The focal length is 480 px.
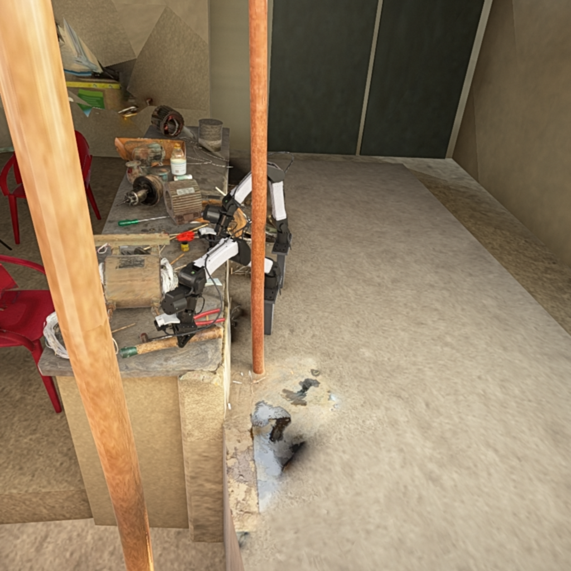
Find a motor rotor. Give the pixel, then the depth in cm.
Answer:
(143, 194), 259.8 cm

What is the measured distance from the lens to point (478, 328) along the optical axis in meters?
2.38

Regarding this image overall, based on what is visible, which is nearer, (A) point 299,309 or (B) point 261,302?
(B) point 261,302

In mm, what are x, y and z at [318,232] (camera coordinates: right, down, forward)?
(217, -351, 3196)

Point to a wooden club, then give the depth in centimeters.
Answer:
(153, 344), 162.0 centimeters

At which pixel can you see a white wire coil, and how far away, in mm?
(50, 333), 1685 mm

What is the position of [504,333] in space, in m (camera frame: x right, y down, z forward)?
(1.081, 0.235, 2.365)

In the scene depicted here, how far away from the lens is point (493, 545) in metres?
1.44

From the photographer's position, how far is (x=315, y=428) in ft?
5.77

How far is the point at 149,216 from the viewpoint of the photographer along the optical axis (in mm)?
2606

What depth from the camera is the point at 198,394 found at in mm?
1661

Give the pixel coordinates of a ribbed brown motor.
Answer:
[180,208]

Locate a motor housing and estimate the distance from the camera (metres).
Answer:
(135,285), 1.782 metres

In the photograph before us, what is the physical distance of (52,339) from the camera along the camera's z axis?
165.9cm

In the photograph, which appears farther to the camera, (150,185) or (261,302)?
(150,185)

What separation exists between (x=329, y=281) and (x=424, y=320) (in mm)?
555

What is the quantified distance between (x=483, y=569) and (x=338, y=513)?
0.43 m

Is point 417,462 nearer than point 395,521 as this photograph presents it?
No

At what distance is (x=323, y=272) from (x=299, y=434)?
1.19 meters

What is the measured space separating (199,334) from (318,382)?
565 millimetres

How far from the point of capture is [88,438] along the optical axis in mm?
1849

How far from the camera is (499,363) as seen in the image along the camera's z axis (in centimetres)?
216.5
